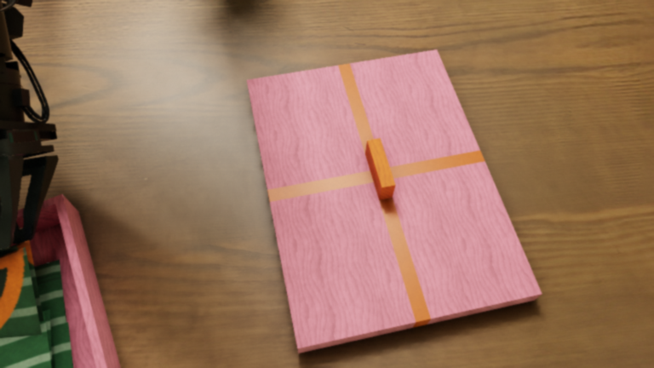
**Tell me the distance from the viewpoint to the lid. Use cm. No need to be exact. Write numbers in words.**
Forty-nine centimetres.

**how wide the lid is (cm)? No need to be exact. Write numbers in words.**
Twenty-three centimetres.

